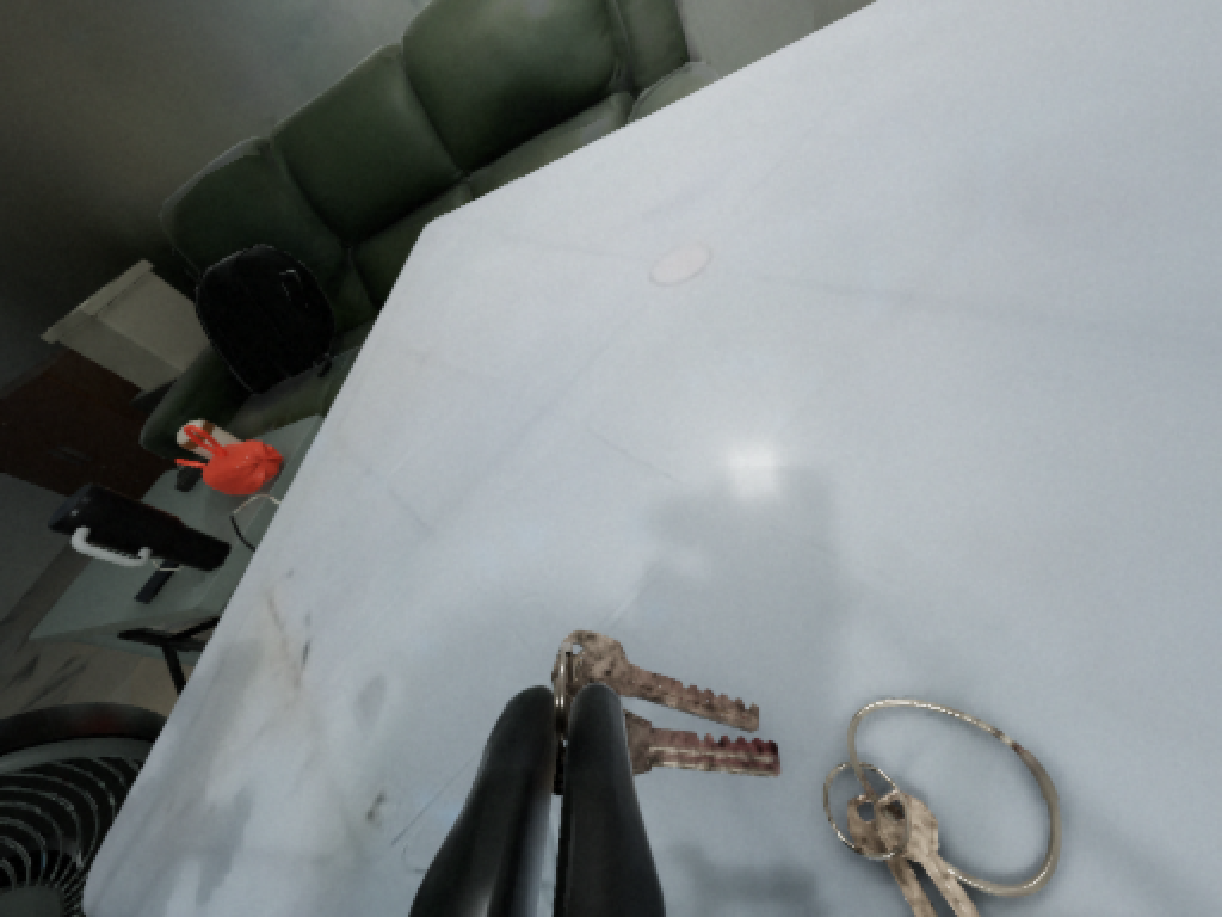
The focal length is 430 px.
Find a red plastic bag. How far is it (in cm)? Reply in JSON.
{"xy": [230, 478], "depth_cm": 102.6}
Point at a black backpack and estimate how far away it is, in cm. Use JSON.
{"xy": [239, 318], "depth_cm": 146.2}
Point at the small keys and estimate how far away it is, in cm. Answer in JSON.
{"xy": [915, 832], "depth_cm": 12.5}
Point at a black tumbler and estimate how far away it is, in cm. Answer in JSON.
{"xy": [156, 540], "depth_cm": 86.6}
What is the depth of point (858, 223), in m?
0.29
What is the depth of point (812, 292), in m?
0.27
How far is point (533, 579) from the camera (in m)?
0.24
